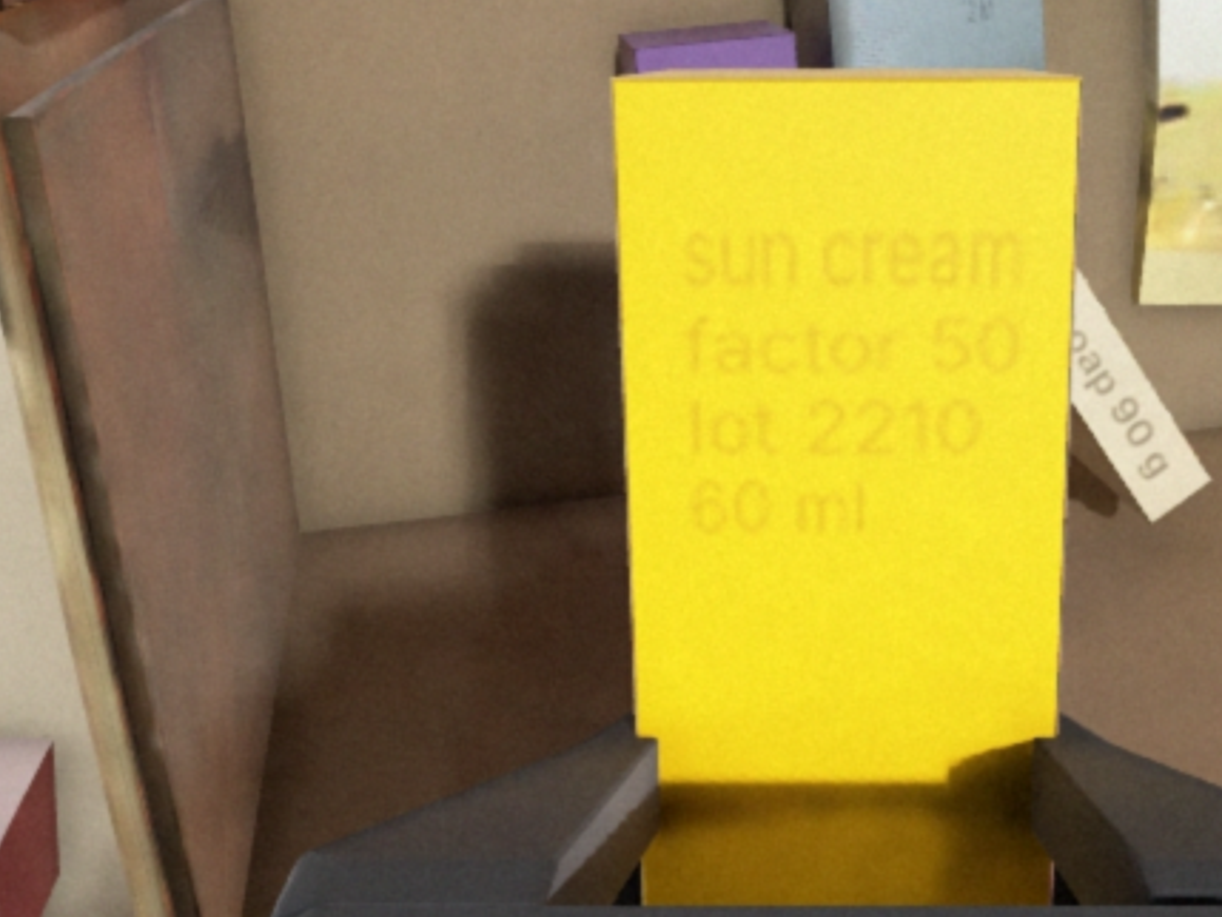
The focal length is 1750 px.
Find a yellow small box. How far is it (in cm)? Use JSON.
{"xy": [901, 408], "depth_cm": 15.7}
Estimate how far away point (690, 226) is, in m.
0.153
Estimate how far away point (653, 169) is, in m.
0.151
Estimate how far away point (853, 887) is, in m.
0.171
